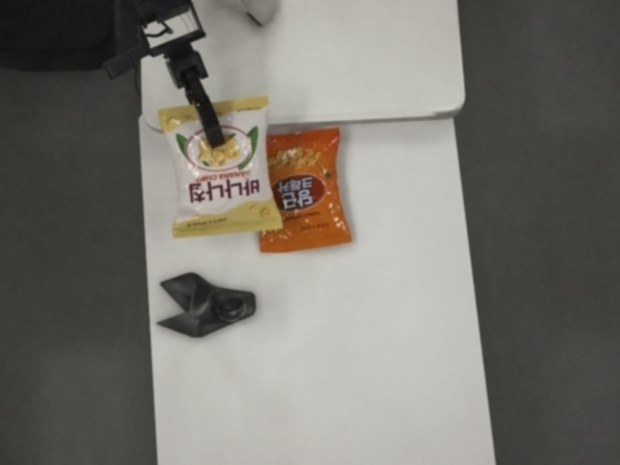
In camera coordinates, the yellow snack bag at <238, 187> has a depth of 1.96 m.
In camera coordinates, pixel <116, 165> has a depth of 2.89 m.
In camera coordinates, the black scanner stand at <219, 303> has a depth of 1.94 m.
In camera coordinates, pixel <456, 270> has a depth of 2.10 m.
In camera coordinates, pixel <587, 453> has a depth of 2.73 m.
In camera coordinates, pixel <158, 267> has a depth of 2.10 m.
